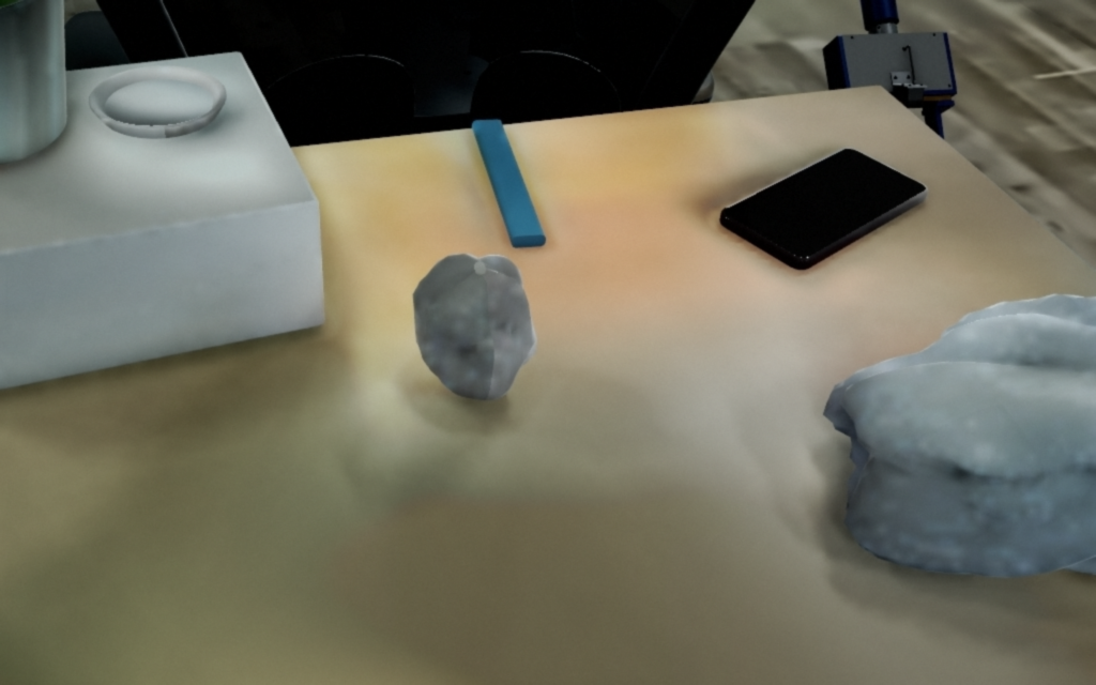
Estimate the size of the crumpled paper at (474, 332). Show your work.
Physical size ≈ 8.0 cm
Edge pixels: (456, 253), (490, 400)
Size in the image = √((490 − 456)² + (400 − 253)²) = 151 px
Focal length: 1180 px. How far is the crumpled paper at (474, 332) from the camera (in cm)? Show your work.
Distance = focal length × physical size / size in the image = 1180 × 8.0 / 151 = 62.5 cm
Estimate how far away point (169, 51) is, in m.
0.849
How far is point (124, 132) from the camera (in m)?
0.647
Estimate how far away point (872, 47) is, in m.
1.482
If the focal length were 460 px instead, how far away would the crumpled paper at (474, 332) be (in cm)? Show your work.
Distance = focal length × physical size / size in the image = 460 × 8.0 / 151 = 24.4 cm
